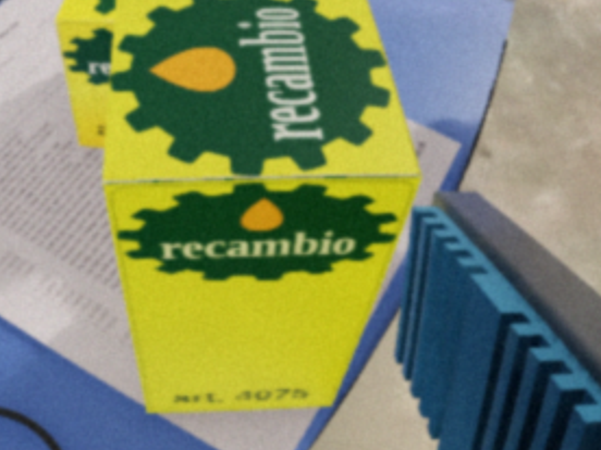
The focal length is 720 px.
<question>depth check: the point at (295, 442) vs the point at (151, 283), which is farther</question>
<answer>point at (295, 442)</answer>
<question>10 centimetres — is the point at (105, 338) closer than that to the camera?</question>
<answer>no</answer>
<question>dist the point at (151, 283) to the point at (118, 314), in cm? Digits only.</question>
<answer>11.0</answer>
<question>So how far is the point at (194, 72) from the point at (105, 338), in cm? Digits only.</question>
<answer>14.7</answer>
<question>Quick check: how far is the point at (508, 272) from the point at (371, 48), in cm? Digits only.</question>
<answer>13.4</answer>
